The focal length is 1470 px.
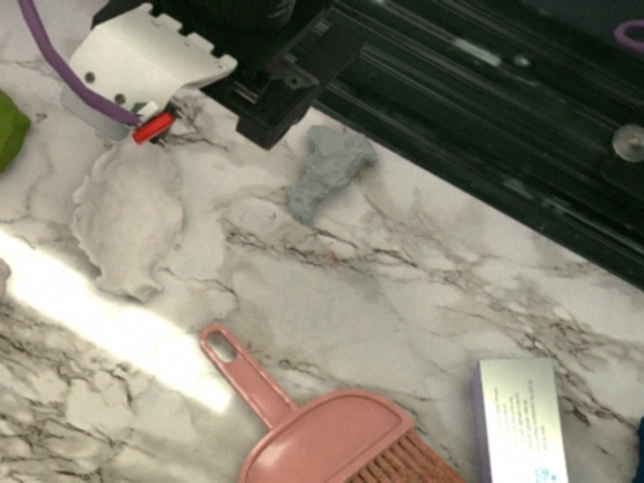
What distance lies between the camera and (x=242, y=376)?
3.010 feet

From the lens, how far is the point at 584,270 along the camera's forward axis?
973mm

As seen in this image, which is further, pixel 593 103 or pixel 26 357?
pixel 593 103

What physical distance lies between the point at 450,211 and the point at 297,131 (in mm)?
118

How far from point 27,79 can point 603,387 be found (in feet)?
1.438

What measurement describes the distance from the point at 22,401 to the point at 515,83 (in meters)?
0.402

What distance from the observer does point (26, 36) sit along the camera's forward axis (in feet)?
3.374

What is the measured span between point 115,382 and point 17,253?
0.364 ft

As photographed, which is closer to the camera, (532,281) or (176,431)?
(176,431)

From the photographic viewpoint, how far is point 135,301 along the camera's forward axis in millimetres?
944

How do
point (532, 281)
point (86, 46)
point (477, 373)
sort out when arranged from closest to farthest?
point (86, 46), point (477, 373), point (532, 281)

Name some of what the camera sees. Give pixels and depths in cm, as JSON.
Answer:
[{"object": "long box", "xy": [524, 390], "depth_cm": 88.9}]

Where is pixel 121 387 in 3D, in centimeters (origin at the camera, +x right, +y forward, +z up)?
(-12.4, 91.7, -9.0)

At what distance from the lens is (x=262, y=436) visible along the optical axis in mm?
908

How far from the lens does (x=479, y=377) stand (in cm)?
89.5

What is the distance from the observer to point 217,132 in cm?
100.3

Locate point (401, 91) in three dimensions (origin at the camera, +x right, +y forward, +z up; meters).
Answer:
(0.056, 1.027, 0.105)

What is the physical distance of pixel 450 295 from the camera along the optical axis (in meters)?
0.959
